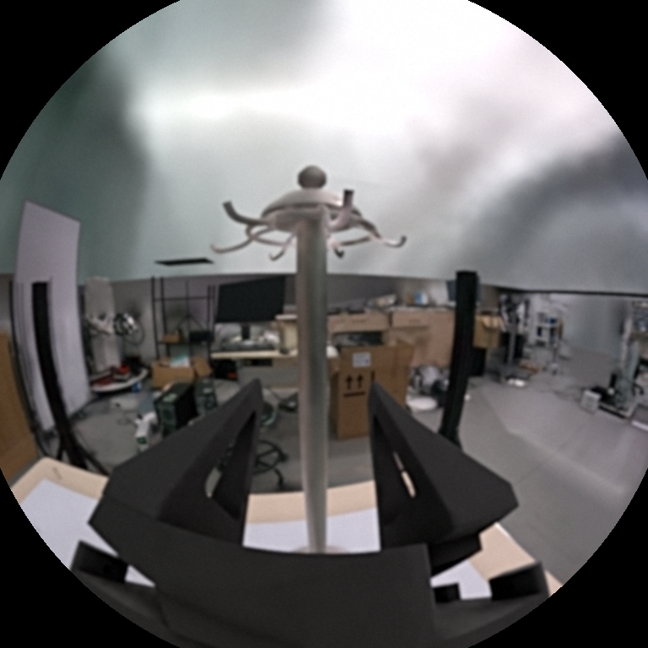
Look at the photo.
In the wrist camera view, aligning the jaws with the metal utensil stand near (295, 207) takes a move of 10 millimeters to the left and 76 millimeters up.
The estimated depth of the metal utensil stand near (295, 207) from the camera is 106 millimeters.
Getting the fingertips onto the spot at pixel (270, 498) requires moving 99 millimeters to the left, 393 millimeters down and 81 millimeters forward.
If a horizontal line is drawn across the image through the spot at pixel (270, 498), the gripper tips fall above it.
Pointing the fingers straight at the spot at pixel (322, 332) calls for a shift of 3 millimeters to the right and 10 millimeters up.
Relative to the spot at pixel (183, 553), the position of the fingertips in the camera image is higher.
